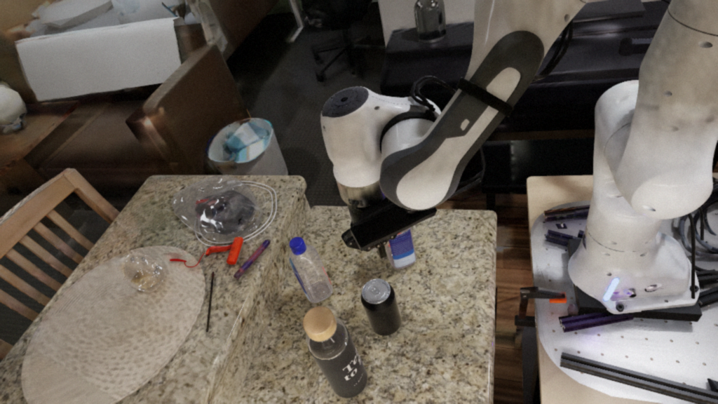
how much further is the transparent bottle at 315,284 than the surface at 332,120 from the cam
332 mm behind.

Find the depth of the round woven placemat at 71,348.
The depth is 866 mm.

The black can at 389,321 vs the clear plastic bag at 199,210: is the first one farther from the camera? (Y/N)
N

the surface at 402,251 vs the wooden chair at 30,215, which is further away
The wooden chair at 30,215 is further.

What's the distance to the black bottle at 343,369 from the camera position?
Roughly 724 mm from the viewpoint.

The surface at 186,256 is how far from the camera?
Its depth is about 985 mm.

